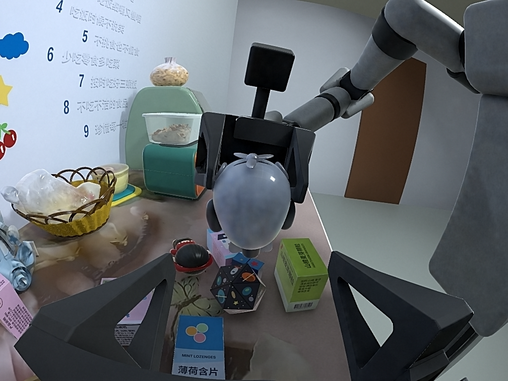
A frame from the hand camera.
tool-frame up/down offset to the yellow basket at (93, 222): Down 0.108 metres
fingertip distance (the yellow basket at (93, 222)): 0.377 metres
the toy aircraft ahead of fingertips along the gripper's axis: 0.018 metres
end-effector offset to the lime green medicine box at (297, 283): Right 0.055 metres, down 0.115 metres, forward 0.092 metres
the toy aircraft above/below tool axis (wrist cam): Up 0.016 metres
